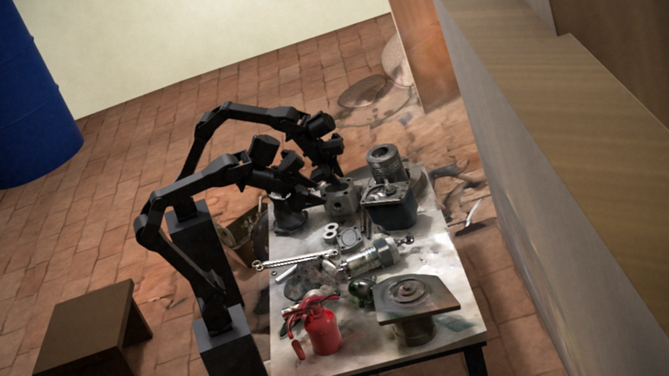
What is the direct line distance between the red canister at x=321, y=330 and the silver spanner at x=298, y=258? 1.4 feet
What is the direct line distance between the spot at x=459, y=32 and the spot at x=241, y=130? 8.0 feet
What is the direct line distance between the spot at x=204, y=269 and the spot at x=449, y=45? 3.6 feet
